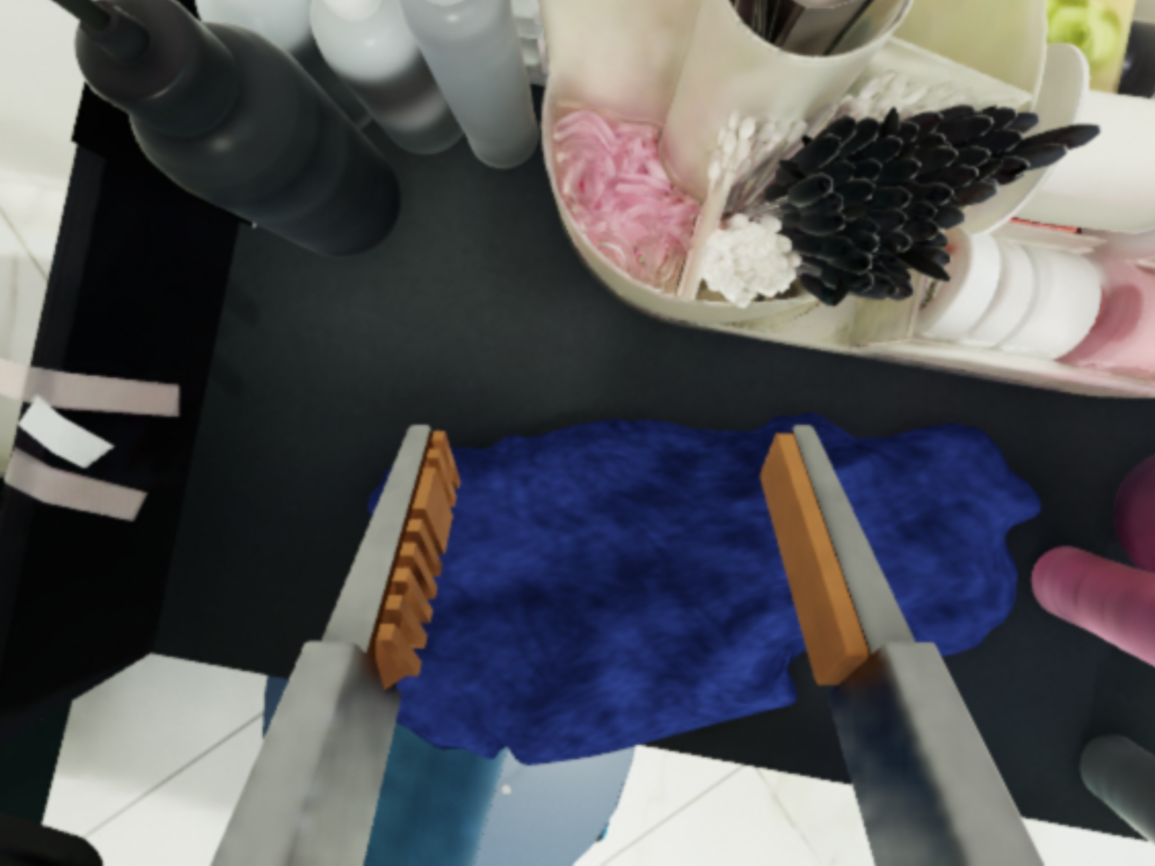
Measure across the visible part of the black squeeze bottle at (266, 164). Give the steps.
Actual span ≈ 5.3 cm
Endpoints: (232, 212), (322, 90)
Apparent span = √((322 - 232)² + (212 - 90)²) = 152 px
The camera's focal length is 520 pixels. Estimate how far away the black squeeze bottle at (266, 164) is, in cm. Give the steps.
Distance from the camera = focal length · actual span / apparent span = 520 · 5.3 / 152 = 18.1 cm
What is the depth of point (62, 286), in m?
0.19
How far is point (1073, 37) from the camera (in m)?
0.18
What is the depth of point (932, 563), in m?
0.22
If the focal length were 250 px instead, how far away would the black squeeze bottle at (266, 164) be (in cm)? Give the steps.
Distance from the camera = focal length · actual span / apparent span = 250 · 5.3 / 152 = 8.7 cm
